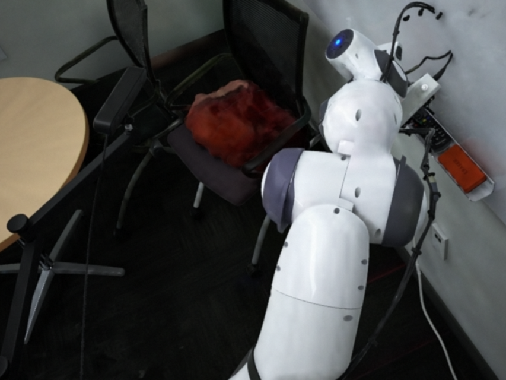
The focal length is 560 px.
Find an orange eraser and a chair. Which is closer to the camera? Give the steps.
Orange eraser: at (464, 167), depth ≈ 123.3 cm
Chair: at (271, 66), depth ≈ 199.2 cm
Comparison: 123.3 < 199.2
Closer to the camera: orange eraser
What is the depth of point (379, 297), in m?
2.13
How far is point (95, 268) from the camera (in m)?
2.38
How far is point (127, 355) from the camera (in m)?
2.17
